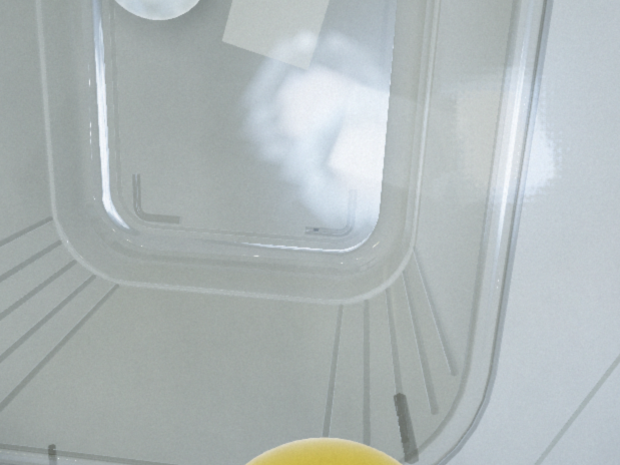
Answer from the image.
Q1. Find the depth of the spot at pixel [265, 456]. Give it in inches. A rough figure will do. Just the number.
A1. 4

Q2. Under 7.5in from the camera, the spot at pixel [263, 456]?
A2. yes

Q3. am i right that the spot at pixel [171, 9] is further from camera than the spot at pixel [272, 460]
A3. yes

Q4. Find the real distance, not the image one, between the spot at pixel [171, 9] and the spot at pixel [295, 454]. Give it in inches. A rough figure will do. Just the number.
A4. 7

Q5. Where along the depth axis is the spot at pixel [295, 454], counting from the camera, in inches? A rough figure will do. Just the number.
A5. 4

